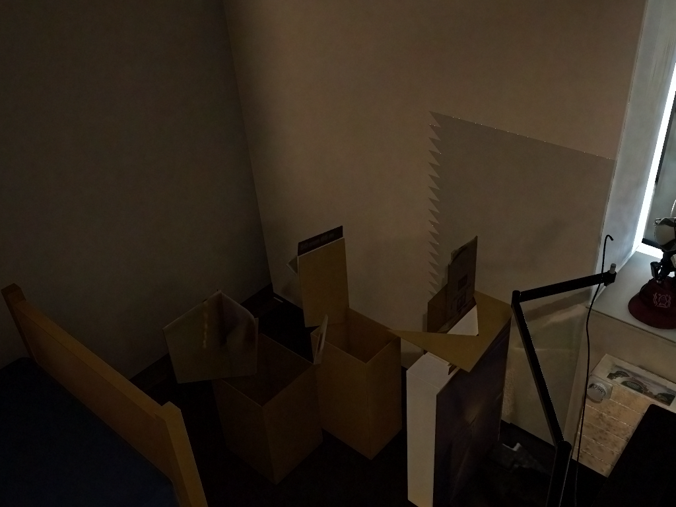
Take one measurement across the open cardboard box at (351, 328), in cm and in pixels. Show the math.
Actual size ≈ 90.9 cm
Edges: (337, 240), (373, 457)
Size in pixels = √((373 - 337)² + (457 - 240)²) = 220 px
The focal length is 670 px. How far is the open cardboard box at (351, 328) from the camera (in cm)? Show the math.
Distance = focal length × actual size / size in pixels = 670 × 90.9 / 220 = 276.8 cm
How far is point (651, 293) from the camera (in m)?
2.230
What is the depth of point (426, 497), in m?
2.494
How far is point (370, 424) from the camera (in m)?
2.638
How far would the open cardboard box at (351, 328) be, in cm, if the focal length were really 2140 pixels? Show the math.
Distance = focal length × actual size / size in pixels = 2140 × 90.9 / 220 = 884.2 cm
